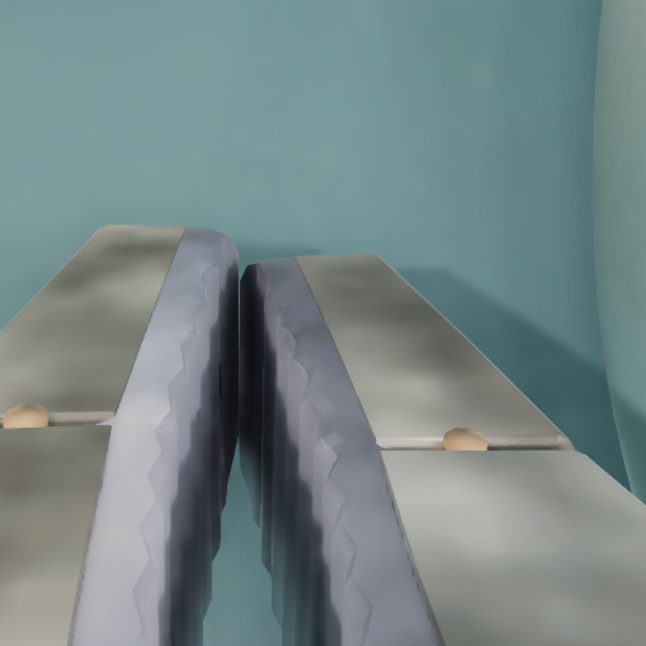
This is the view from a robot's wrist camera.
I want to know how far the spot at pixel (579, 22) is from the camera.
It's 145mm away.
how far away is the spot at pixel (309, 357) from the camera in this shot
96mm, roughly.
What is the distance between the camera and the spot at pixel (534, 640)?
65mm.
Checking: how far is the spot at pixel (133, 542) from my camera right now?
The camera is 68mm from the spot at pixel (133, 542).
